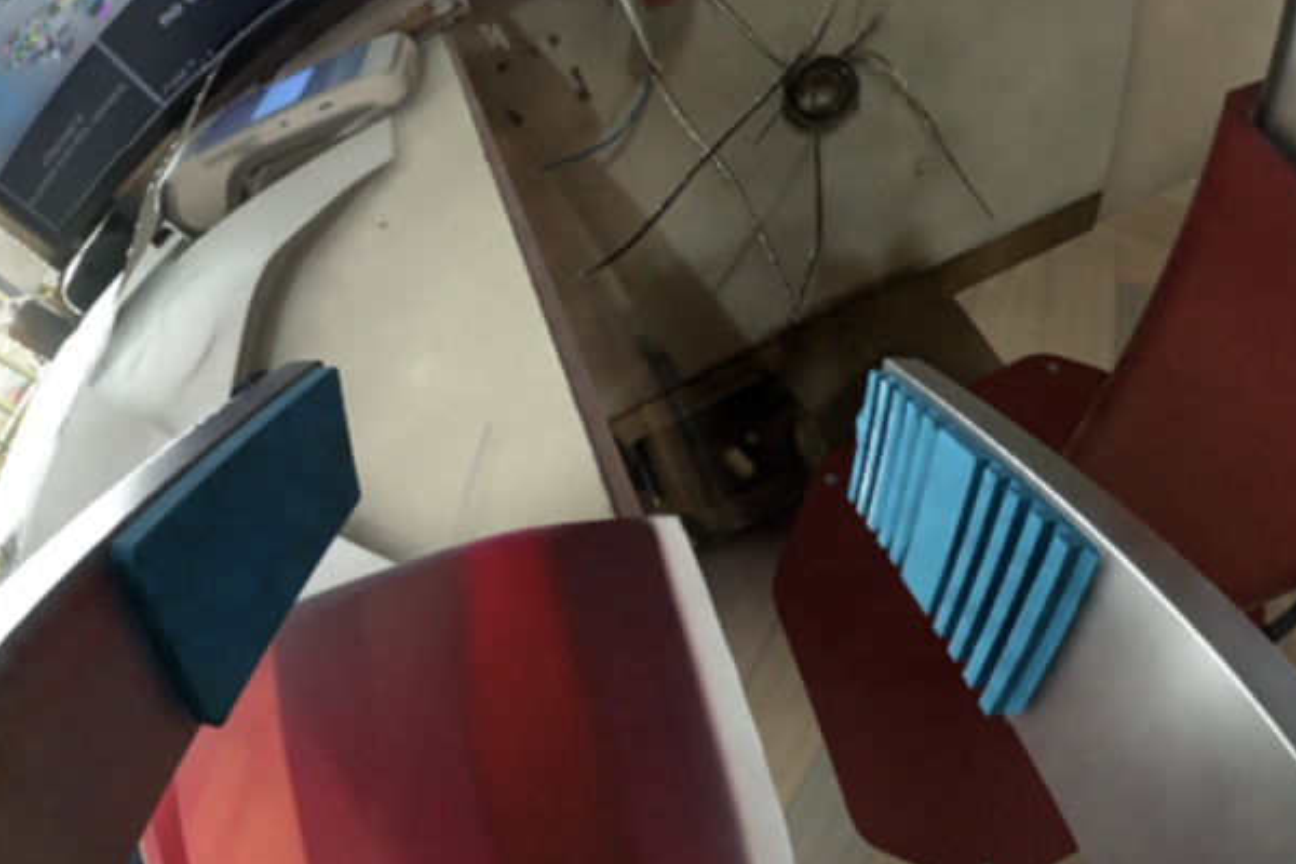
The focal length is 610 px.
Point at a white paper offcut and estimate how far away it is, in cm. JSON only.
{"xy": [76, 346], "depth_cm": 36.6}
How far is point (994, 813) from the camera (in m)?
0.420
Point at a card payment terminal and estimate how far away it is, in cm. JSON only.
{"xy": [273, 124], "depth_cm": 27.2}
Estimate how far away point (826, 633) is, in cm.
56.9
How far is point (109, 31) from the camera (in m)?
0.278
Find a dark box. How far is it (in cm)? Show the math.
Position in the image: (761, 437)
Endpoints: (654, 501), (812, 420)
Apparent span = √((812 - 654)² + (501 - 420)²) = 178 px
Actual span ≈ 26.5 cm
Distance = focal length × actual span / apparent span = 610 × 26.5 / 178 = 90.8 cm
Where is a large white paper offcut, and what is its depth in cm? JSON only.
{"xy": [193, 318], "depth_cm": 24.5}
